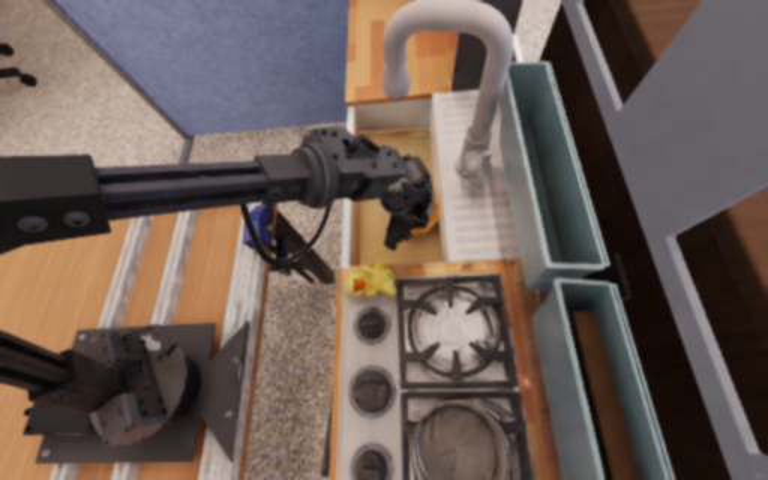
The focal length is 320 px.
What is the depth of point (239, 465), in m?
0.387
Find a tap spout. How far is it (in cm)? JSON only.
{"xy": [414, 18], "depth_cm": 30.6}
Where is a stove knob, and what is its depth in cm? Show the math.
Position in the image: (371, 399)
Edges: (352, 392), (391, 392)
Size in the image = 391 - 352 = 39 px
Actual size ≈ 4.6 cm
Depth = focal length · actual size / size in the image = 320 · 4.6 / 39 = 37.7 cm
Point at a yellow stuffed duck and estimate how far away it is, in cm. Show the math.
Position in the image: (383, 273)
Edges: (345, 289), (392, 276)
Size in the image = √((392 - 345)² + (289 - 276)²) = 49 px
Actual size ≈ 6.5 cm
Depth = focal length · actual size / size in the image = 320 · 6.5 / 49 = 42.4 cm
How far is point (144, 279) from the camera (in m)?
0.502
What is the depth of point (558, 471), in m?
0.352
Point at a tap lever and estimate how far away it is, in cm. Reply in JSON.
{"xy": [480, 174], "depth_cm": 43.7}
